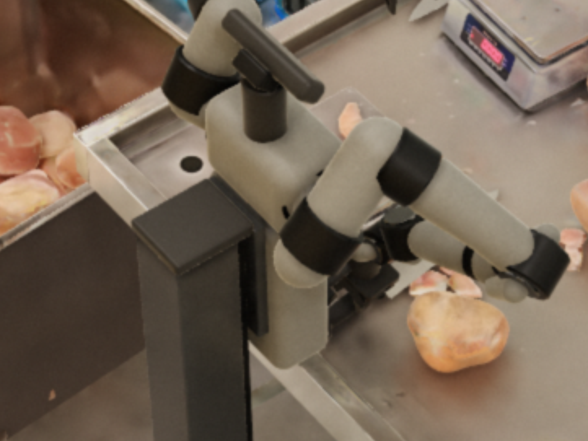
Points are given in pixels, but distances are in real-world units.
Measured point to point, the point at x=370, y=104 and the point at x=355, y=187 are 0.72 m apart.
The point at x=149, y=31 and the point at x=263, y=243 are 1.18 m apart.
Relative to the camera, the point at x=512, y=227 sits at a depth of 3.98 m.
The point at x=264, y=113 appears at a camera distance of 3.98 m.
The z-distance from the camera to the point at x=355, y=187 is 3.93 m.
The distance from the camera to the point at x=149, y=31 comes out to 5.20 m.
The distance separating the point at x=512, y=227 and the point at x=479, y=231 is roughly 0.05 m.
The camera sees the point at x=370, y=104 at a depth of 4.64 m.
